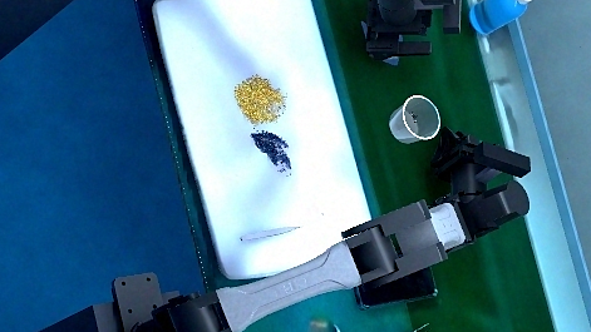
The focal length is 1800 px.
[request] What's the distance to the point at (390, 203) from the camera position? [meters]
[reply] 2.83 m
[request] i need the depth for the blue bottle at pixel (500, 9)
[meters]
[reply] 2.95 m
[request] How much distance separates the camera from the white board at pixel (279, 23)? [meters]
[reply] 2.79 m
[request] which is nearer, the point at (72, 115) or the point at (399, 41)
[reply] the point at (399, 41)
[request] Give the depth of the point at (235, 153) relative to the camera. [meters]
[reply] 2.68 m
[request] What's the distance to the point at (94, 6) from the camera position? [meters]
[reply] 3.54 m
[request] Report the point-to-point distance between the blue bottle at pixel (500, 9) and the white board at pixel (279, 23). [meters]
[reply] 0.40 m
